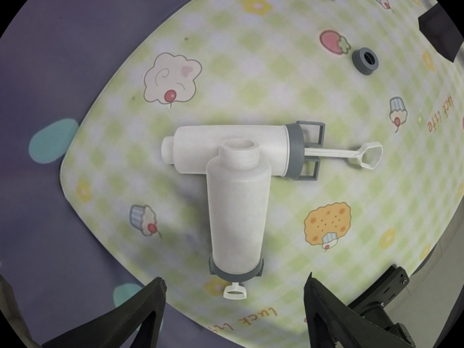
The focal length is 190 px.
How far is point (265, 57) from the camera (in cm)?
16.9
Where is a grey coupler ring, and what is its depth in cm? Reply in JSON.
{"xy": [359, 60], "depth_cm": 15.1}
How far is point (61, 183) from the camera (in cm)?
20.9
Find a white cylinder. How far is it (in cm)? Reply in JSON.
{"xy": [242, 168], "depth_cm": 11.0}
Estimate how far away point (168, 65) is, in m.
0.176
